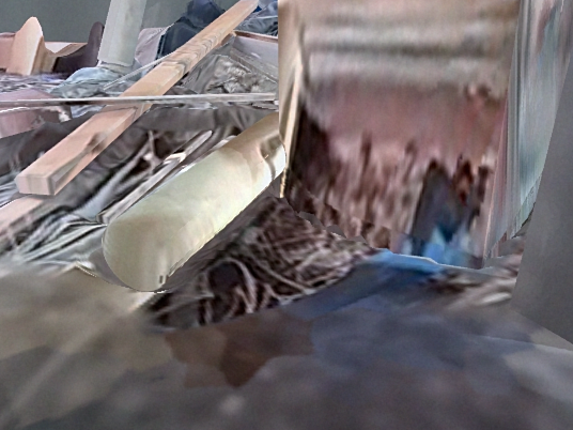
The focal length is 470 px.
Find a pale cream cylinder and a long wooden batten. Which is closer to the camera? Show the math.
Pale cream cylinder: pixel (144, 262), depth ≈ 26.3 cm
Long wooden batten: pixel (79, 141), depth ≈ 37.9 cm
Comparison: 26.3 < 37.9
Closer: pale cream cylinder
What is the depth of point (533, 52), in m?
0.293
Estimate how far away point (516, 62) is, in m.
0.268
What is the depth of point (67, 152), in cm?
36.4
